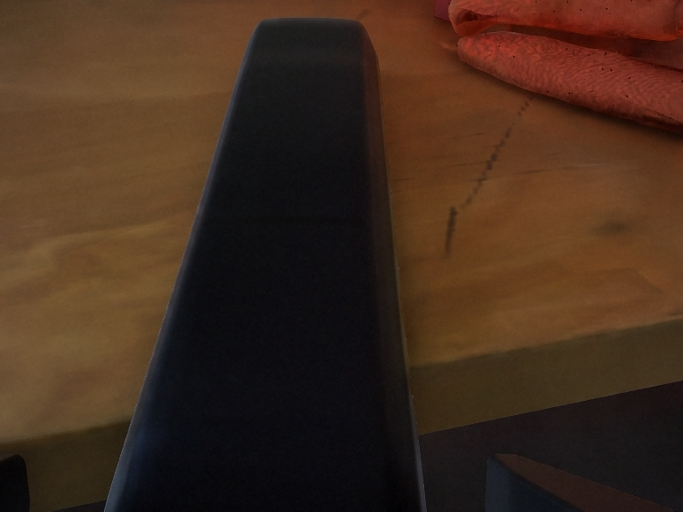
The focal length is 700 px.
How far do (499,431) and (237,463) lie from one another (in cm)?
34.4

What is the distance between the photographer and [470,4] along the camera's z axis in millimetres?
266

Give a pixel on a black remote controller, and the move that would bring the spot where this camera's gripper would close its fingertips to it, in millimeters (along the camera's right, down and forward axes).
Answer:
[252, 350], offset (-1, -19, 3)

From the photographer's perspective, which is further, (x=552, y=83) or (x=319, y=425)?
(x=552, y=83)

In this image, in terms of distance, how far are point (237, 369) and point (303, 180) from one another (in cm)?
5.7

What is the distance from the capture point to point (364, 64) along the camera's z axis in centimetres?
21.3

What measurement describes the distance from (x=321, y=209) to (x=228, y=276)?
28 mm

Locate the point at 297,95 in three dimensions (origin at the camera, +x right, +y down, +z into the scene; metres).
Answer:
(-0.012, -0.043, 0.188)

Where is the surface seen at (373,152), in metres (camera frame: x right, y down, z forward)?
(0.008, -0.025, 0.172)

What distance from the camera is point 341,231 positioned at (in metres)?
0.14

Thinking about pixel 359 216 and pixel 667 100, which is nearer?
pixel 359 216

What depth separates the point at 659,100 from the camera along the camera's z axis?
227 mm

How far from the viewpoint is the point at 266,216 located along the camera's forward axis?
0.470 ft

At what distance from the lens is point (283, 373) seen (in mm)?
108

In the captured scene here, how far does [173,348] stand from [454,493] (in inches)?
11.98

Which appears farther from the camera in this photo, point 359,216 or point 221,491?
point 359,216

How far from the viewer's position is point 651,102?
0.23m

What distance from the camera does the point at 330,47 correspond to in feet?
0.72
